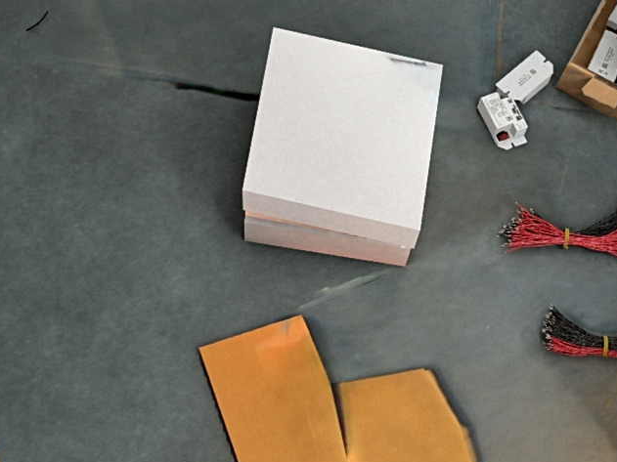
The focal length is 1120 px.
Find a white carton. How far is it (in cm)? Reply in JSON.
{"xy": [331, 150], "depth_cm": 132.4}
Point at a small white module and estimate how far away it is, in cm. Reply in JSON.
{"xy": [538, 72], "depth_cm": 152.3}
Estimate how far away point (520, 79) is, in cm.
151.7
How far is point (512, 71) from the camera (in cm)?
152.0
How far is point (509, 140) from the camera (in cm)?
151.5
